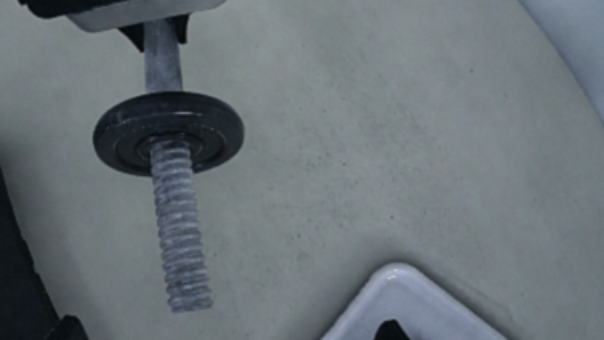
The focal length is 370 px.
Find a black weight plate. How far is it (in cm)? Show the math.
Position in the image: (213, 145)
Endpoints: (93, 140), (244, 125)
Size in pixels = sqrt((244 - 93)^2 + (140 - 125)^2) = 152 px
Real size: about 8.7 cm
Distance = focal length * real size / size in pixels = 370 * 8.7 / 152 = 21.2 cm
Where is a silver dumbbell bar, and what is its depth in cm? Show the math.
Position in the image: (165, 177)
Endpoints: (158, 229), (200, 222)
Size in pixels = sqrt((200 - 158)^2 + (229 - 222)^2) = 43 px
Real size: about 2.3 cm
Distance = focal length * real size / size in pixels = 370 * 2.3 / 43 = 19.8 cm
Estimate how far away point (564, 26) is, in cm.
36.3
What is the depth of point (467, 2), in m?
0.414
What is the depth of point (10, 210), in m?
0.306
